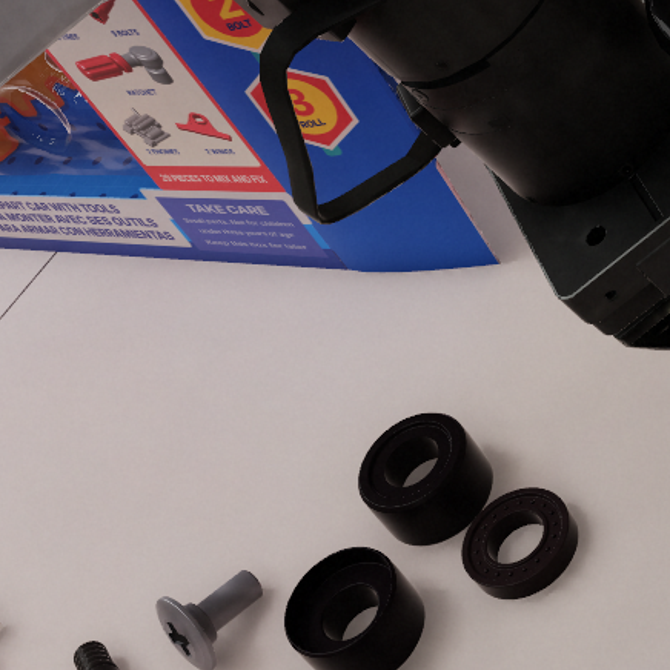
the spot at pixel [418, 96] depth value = 448 mm
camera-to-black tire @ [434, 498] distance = 645 mm
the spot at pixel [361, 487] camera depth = 665 mm
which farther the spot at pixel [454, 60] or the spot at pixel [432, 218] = the spot at pixel [432, 218]
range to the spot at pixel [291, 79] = 703 mm
